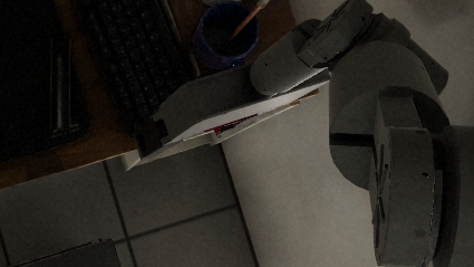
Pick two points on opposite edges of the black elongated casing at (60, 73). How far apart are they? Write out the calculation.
Physical size ≈ 14.1 cm
Edges: (60, 37), (60, 129)
Size in the image = 129 − 37 = 92 px
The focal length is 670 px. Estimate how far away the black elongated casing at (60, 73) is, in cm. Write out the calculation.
Distance from the camera = focal length × physical size / size in the image = 670 × 14.1 / 92 = 102.7 cm
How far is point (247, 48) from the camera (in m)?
1.031
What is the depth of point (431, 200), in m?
0.317
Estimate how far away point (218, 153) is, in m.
1.821
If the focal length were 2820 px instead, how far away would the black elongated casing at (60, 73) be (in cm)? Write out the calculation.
Distance from the camera = focal length × physical size / size in the image = 2820 × 14.1 / 92 = 432.2 cm
